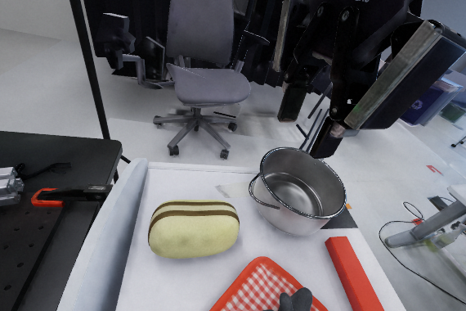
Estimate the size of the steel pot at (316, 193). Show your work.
Real span ≈ 11.3 cm
Edges: (262, 157), (326, 222)
Apparent span = √((326 − 262)² + (222 − 157)²) = 91 px
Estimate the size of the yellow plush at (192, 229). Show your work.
Real span ≈ 8.2 cm
Edges: (148, 229), (239, 229)
Apparent span = 239 − 148 = 91 px
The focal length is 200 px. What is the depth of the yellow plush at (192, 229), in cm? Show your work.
Depth = focal length × real span ÷ apparent span = 200 × 8.2 ÷ 91 = 18.0 cm
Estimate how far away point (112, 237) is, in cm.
18.2
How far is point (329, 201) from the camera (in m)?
0.302
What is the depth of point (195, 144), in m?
1.555
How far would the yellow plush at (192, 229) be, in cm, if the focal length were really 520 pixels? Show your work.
Depth = focal length × real span ÷ apparent span = 520 × 8.2 ÷ 91 = 46.9 cm
